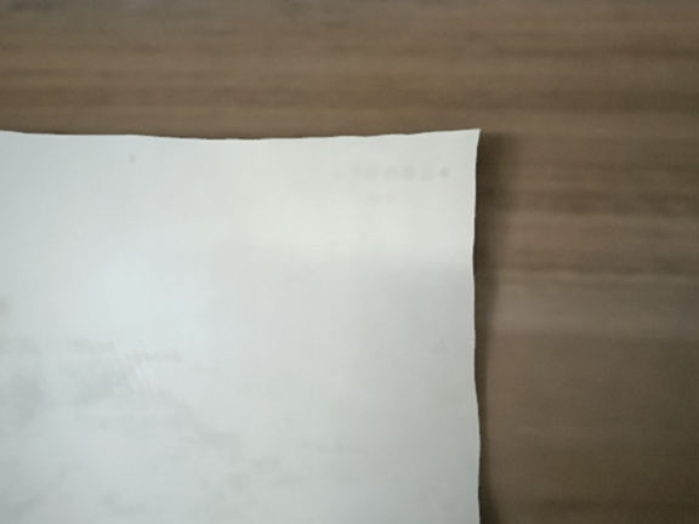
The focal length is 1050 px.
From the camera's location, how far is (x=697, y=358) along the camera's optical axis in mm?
207

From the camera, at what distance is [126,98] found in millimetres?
227

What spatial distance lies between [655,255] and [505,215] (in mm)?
32

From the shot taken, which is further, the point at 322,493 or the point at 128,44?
the point at 128,44

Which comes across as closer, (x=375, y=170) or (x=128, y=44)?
(x=375, y=170)

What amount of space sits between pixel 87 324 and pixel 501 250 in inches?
3.37

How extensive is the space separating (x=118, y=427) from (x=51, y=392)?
0.051 ft

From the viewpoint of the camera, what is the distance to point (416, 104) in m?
0.221

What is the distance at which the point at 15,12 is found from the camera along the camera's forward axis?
23.3 cm

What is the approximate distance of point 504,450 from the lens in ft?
0.680

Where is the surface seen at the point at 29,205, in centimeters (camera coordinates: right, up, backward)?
(-6.4, 1.1, -21.2)

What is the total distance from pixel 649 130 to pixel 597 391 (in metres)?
0.055

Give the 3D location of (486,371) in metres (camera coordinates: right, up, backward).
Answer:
(0.028, -0.022, -0.210)

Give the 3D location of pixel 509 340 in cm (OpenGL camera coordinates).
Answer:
(3.2, -1.6, -21.1)

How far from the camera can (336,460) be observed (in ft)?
0.678

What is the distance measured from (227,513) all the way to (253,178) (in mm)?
67

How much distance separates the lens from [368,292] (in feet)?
0.684

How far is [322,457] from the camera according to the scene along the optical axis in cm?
20.7

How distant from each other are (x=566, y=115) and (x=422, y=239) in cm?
4.2

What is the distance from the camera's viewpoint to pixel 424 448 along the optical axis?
20.6 centimetres
